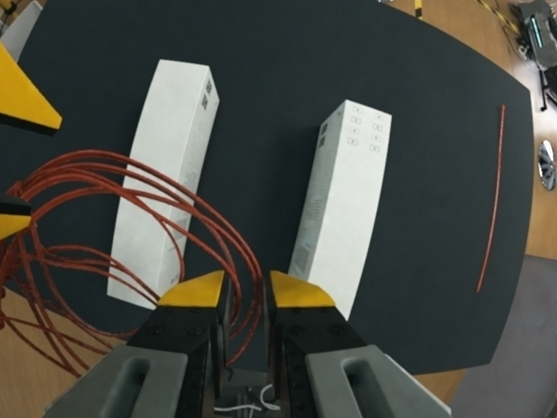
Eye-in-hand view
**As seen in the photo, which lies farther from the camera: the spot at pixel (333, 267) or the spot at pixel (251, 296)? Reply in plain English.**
In this photo, of the spot at pixel (333, 267) and the spot at pixel (251, 296), the more distant one is the spot at pixel (251, 296).

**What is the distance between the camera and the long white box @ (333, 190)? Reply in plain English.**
The camera is separated from the long white box @ (333, 190) by 29.0 centimetres.

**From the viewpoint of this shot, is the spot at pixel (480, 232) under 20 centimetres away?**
No.

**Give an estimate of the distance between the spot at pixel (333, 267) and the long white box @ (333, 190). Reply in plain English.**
The long white box @ (333, 190) lies at a distance from the spot at pixel (333, 267) of about 8.3 centimetres.

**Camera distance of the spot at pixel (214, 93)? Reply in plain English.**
The photo places the spot at pixel (214, 93) at a depth of 33.3 centimetres.

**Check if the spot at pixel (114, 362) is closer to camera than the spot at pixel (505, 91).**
Yes.

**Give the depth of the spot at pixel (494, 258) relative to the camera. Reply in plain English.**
From the lens, the spot at pixel (494, 258) is about 45.5 centimetres away.

